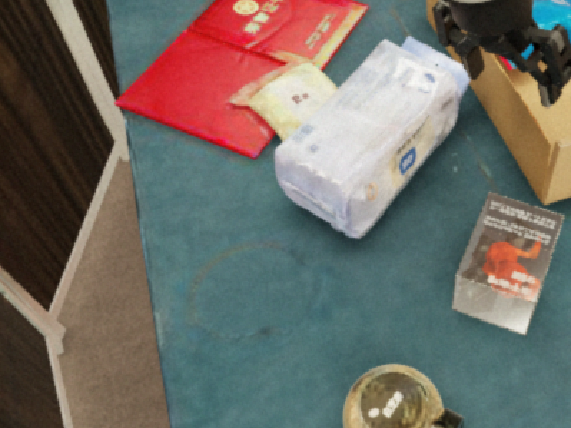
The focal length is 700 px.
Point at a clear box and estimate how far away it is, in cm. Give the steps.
Position in the image: (504, 242)
Edge pixels: (485, 321), (524, 203)
Apparent span = √((524 − 485)² + (321 − 203)²) = 124 px
True span ≈ 13.1 cm
Distance = focal length × true span ÷ apparent span = 700 × 13.1 ÷ 124 = 74.0 cm
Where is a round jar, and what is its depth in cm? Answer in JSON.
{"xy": [399, 411], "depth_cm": 61.8}
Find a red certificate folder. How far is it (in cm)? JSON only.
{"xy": [262, 39], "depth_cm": 100.1}
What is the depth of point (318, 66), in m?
0.97
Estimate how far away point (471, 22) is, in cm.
61.9
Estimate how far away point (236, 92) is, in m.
0.93
